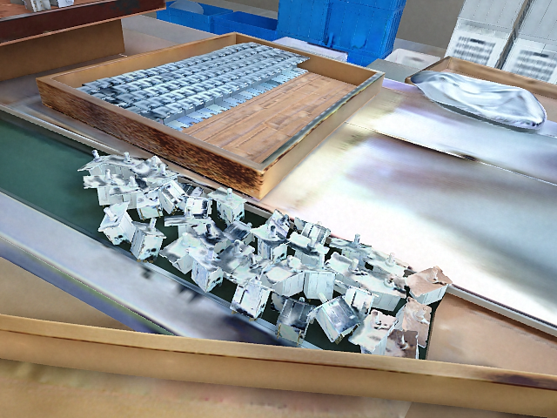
Prompt: Depth estimate for point x=309, y=112, please. Use cm.
Response: 66.3

Prompt: Is the boxy mechanism at x=297, y=321 in front of the plastic bag at x=526, y=107, as seen from the camera? Reply YES or NO.
Response: YES.

Prompt: distance from camera to point x=113, y=242? Use cm.
Response: 39.5

Prompt: Which of the two, point x=365, y=335 or point x=32, y=151, is further from the camera?
Response: point x=32, y=151

Prompt: Looking at this photo, is point x=177, y=106 farther from the camera than point x=287, y=94? Reply YES or NO.
Response: NO.

Prompt: How far are the plastic bag at x=526, y=107 and point x=113, y=242 from each other? Use cm.
Response: 75.0

Prompt: I'd like the distance from the camera to point x=41, y=16. Use cm.
Response: 57.7

